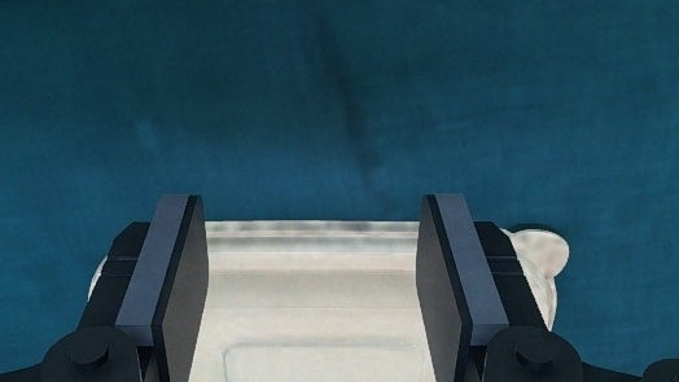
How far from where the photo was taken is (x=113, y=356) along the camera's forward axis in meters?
0.09

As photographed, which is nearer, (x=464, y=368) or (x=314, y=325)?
(x=464, y=368)

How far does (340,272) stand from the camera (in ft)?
0.61

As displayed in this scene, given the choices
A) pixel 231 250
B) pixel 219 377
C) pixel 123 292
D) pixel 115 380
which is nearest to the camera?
pixel 115 380

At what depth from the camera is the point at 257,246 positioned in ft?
0.57

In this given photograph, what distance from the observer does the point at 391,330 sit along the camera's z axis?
192mm

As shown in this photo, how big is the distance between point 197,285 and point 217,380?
0.08 meters

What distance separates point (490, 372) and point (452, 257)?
0.084 ft

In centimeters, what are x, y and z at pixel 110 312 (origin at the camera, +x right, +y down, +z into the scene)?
(-3.4, 1.8, 10.8)

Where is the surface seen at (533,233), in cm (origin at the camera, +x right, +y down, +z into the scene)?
(4.7, 1.0, 17.8)

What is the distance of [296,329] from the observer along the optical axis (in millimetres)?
190

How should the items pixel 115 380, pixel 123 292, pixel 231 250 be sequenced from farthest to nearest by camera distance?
pixel 231 250 → pixel 123 292 → pixel 115 380

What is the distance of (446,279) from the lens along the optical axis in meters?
0.11

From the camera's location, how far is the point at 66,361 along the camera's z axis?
0.304ft

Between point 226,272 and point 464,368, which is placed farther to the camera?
point 226,272

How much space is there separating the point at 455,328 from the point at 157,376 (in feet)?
0.14

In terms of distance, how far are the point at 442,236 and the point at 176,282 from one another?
43mm

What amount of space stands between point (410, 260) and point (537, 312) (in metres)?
0.07

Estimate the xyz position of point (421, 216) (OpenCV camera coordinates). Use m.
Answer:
(0.015, 0.005, 0.136)

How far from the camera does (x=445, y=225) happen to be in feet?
0.40

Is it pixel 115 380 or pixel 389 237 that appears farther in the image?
pixel 389 237

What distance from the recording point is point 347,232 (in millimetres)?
176
